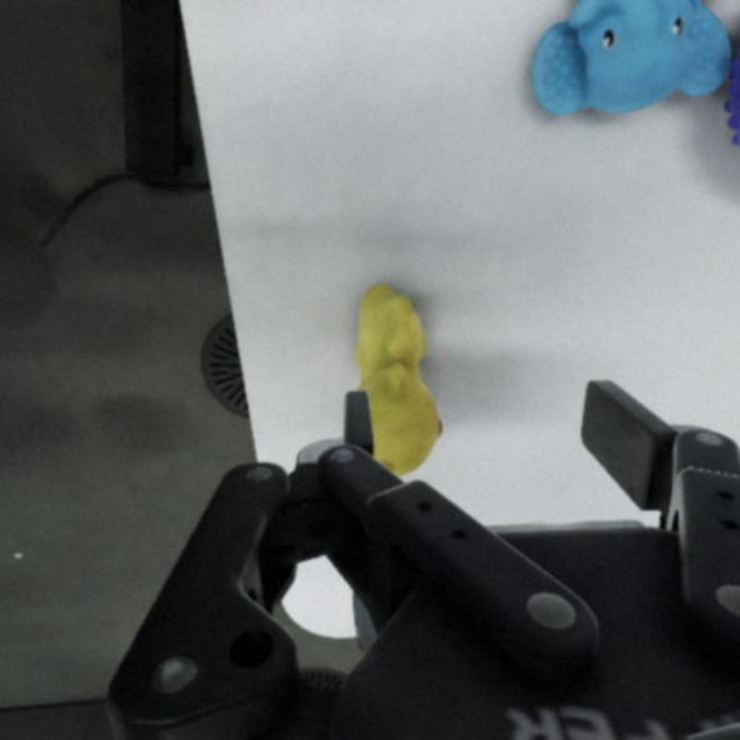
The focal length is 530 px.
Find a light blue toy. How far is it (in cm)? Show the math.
Position in the image: (602, 47)
Edge pixels: (533, 57), (730, 57)
Span in the image = 730 − 533 = 197 px
Physical span ≈ 7.8 cm
Distance from the camera = focal length × physical span / span in the image = 530 × 7.8 / 197 = 21.0 cm
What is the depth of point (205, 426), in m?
0.990
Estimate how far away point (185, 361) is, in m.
0.943
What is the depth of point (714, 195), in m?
0.248
